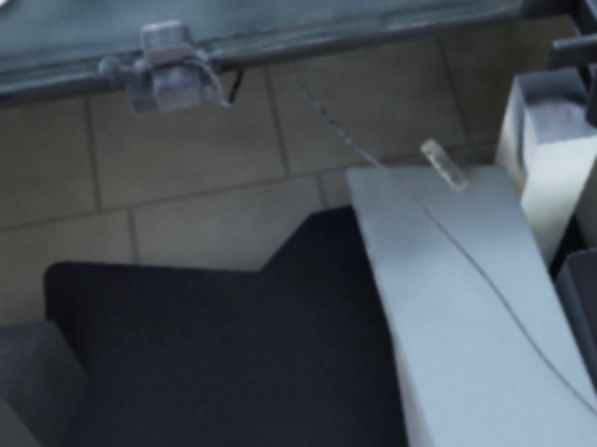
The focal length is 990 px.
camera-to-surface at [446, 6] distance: 1.0 metres
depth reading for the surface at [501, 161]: 1.4 metres
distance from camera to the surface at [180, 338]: 1.7 metres
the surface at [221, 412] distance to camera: 1.6 metres
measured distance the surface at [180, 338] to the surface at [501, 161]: 0.6 metres
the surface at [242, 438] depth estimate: 1.6 metres
